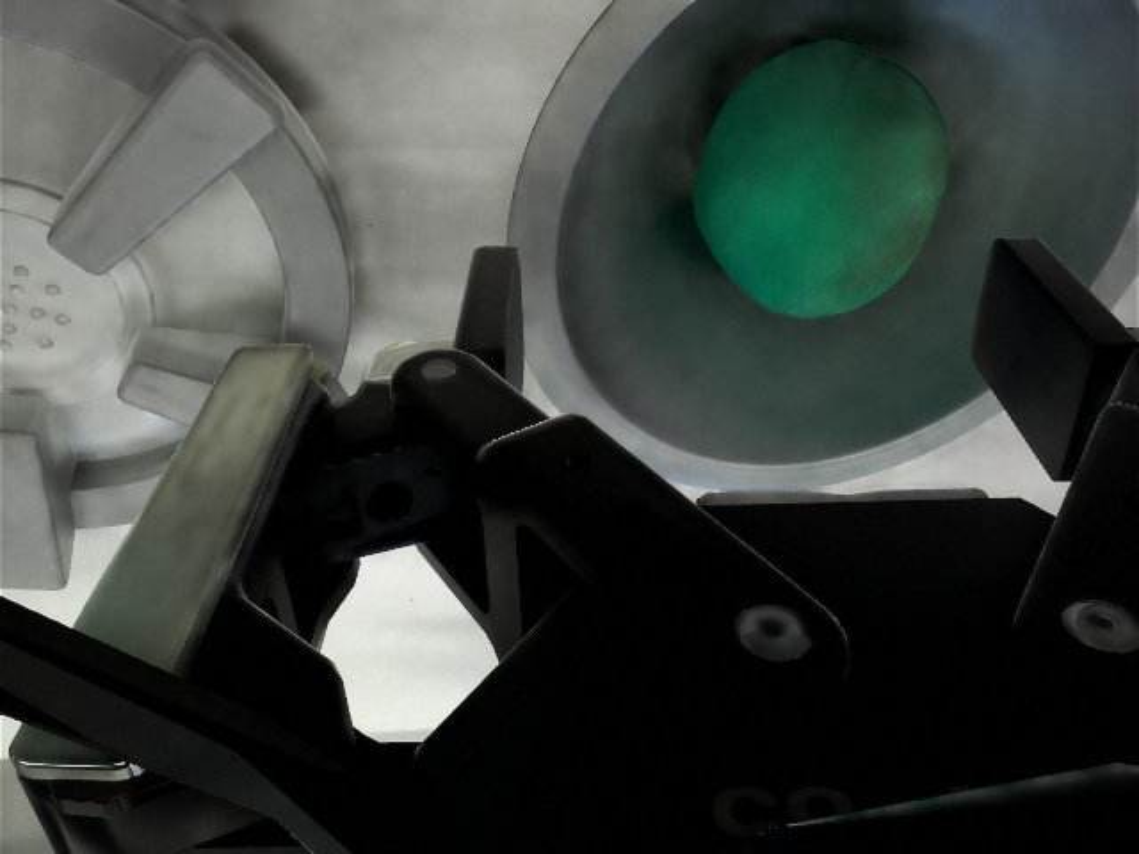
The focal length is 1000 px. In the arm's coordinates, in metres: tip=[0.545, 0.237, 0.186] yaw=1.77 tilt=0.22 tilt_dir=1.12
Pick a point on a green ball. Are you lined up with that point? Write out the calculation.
Green ball: pixel (803, 132)
Going straight down, the gripper lands at: (624, 63)
Gap right in the image: about 0.036 m
Gap up in the image: about -0.008 m
Image right, in the arm's axes = (cos(yaw), sin(yaw)) = (cos(1.77), sin(1.77)) = (-0.198, 0.980)
Image up, in the arm's axes = (-sin(yaw), cos(yaw)) = (-0.980, -0.198)
Move = gap right * image right + gap up * image up = 0.036 * (-0.198, 0.980) + (-0.008) * (-0.980, -0.198) = (0.001, 0.037) m
New position = tip + move = (0.545, 0.237) + (0.001, 0.037) = (0.546, 0.274) m
Distance to move = sqrt(0.001^2 + 0.037^2) = 0.037 m
Lined up (within 0.02 m)? 0.037 >= 0.02, so no
